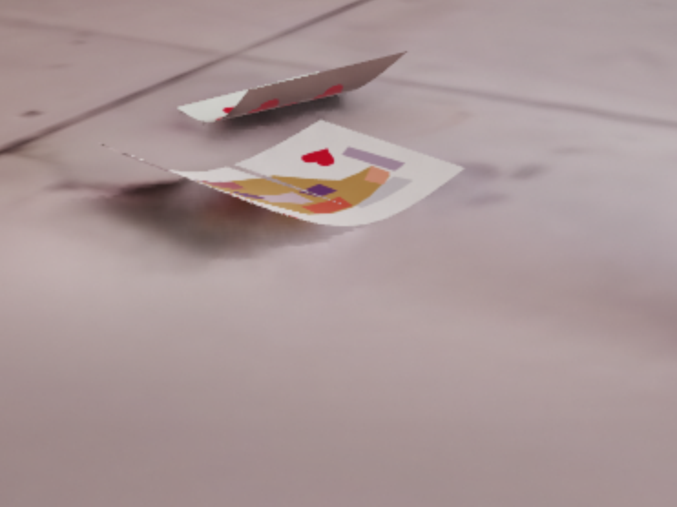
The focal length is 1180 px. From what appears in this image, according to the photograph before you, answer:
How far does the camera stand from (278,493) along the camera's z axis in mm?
194

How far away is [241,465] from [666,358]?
0.291ft

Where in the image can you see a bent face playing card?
[336,165]

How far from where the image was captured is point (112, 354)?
0.778 feet

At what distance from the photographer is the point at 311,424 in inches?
8.39

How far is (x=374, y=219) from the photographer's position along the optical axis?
0.297 metres

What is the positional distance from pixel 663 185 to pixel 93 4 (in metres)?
0.287

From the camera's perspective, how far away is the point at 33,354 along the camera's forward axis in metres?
0.238

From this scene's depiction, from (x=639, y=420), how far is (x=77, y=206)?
0.524 feet

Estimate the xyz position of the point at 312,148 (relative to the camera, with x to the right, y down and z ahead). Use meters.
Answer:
(-0.007, -0.030, 0.339)

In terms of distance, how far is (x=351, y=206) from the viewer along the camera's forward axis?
12.01 inches

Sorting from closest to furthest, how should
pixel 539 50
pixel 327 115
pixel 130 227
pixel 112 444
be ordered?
1. pixel 112 444
2. pixel 130 227
3. pixel 327 115
4. pixel 539 50

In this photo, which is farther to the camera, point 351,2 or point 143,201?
point 351,2

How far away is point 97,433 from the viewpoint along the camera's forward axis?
0.211 meters

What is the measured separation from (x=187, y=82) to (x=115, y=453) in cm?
22.1

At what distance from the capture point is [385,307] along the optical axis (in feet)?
0.834

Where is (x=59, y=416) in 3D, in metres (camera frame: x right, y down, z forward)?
(-0.051, 0.030, 0.217)

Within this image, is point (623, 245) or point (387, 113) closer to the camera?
point (623, 245)
